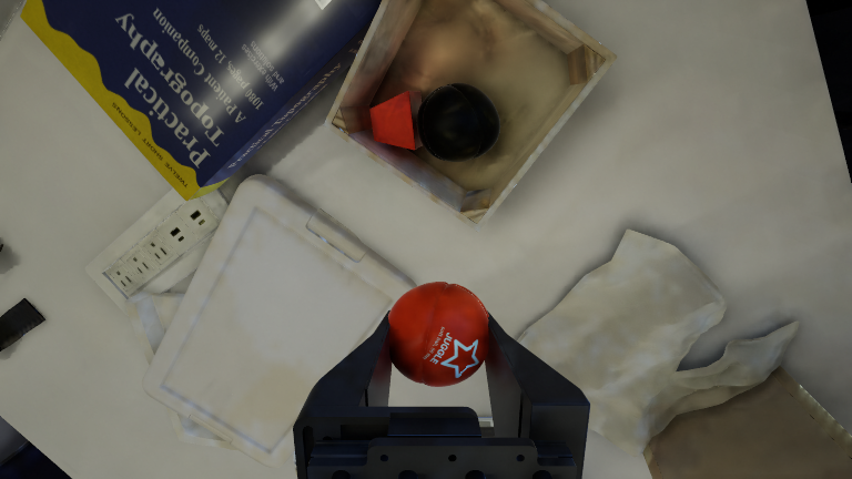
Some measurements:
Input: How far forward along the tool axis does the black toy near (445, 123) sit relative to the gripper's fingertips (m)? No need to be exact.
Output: 0.06 m
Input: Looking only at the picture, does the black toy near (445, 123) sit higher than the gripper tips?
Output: Yes
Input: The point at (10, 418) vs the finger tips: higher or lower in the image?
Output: Lower
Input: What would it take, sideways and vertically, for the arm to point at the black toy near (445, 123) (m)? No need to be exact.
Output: Right by 0.01 m and up by 0.11 m
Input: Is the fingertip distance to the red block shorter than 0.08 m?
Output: No
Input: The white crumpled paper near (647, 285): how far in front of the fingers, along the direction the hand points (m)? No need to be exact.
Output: 0.09 m
